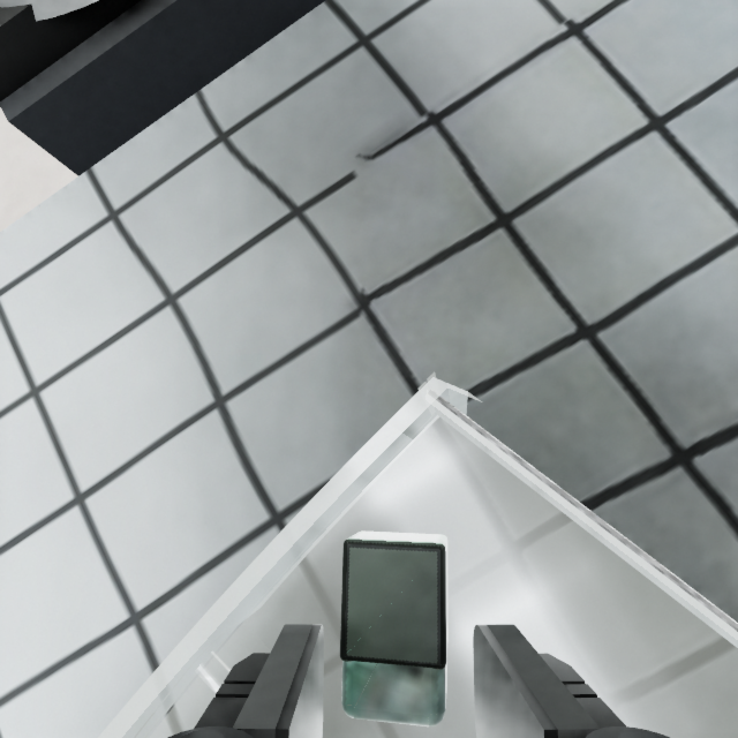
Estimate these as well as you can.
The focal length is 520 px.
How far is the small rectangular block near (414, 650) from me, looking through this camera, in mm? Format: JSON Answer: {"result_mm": 95}
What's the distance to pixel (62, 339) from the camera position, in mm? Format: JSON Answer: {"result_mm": 162}
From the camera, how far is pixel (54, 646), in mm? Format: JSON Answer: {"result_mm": 143}
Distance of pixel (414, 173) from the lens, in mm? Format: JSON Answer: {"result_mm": 152}
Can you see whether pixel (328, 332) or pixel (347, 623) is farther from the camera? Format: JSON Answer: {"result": "pixel (328, 332)"}
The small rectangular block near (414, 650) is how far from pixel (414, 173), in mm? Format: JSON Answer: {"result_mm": 123}
